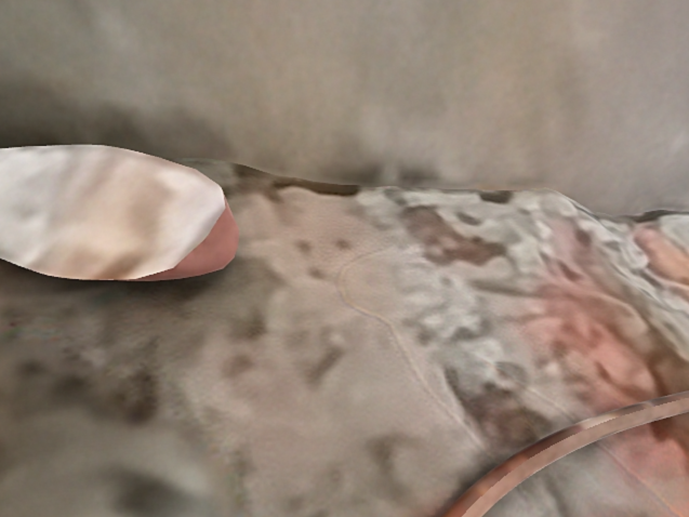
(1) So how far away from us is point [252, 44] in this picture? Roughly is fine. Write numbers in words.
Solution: Sixteen centimetres.
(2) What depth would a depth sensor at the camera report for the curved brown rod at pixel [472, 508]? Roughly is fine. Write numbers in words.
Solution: Eleven centimetres.
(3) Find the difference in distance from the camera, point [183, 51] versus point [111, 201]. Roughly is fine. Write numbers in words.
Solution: Three centimetres.
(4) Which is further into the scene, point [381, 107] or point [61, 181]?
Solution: Point [381, 107].
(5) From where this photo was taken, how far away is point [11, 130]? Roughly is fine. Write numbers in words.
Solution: Sixteen centimetres.
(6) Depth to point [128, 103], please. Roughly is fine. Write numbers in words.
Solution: Seventeen centimetres.
